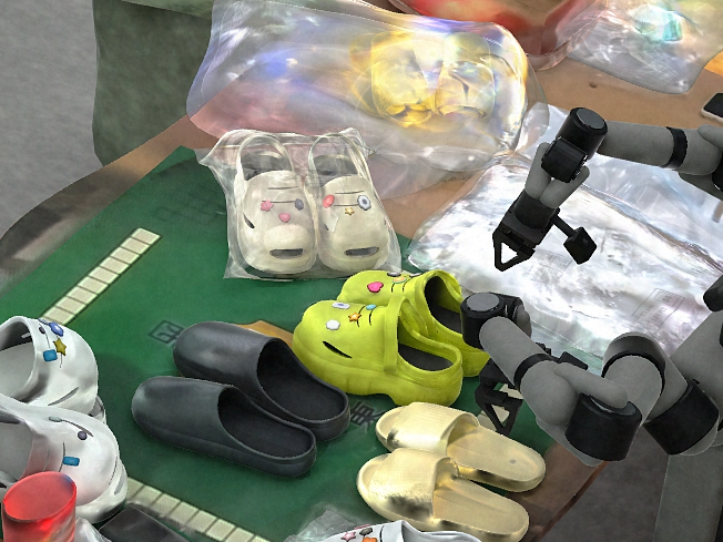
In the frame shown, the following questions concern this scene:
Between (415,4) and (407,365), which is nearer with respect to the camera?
(407,365)

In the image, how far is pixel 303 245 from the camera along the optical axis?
4265 millimetres

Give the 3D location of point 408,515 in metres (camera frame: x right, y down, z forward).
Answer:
(0.067, 0.351, 3.849)

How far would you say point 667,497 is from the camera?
3.96 meters

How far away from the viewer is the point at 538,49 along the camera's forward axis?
4.85 m

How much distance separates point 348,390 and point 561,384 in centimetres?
62.0

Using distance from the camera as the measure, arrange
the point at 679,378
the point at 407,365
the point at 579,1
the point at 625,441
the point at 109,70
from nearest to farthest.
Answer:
the point at 625,441
the point at 679,378
the point at 407,365
the point at 579,1
the point at 109,70

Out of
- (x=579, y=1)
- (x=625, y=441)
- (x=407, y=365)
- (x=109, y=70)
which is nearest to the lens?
(x=625, y=441)

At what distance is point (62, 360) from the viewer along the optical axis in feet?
12.62

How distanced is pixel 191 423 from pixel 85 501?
9.93 inches

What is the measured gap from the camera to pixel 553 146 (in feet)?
13.09

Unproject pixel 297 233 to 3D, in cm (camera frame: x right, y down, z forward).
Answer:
(-10.1, -6.0, 426.5)

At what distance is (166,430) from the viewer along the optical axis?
3945mm

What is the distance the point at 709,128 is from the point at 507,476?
0.63 m

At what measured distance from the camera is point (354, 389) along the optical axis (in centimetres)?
407.5

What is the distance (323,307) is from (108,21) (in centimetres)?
137.2

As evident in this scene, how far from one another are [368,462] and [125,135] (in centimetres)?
164.3

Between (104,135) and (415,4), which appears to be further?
(104,135)

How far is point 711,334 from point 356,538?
599mm

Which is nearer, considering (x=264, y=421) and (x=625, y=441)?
(x=625, y=441)

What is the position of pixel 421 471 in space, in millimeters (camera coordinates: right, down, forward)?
(87, 288, 3865)

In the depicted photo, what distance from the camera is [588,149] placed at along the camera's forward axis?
13.210 ft

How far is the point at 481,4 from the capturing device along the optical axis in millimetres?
4872
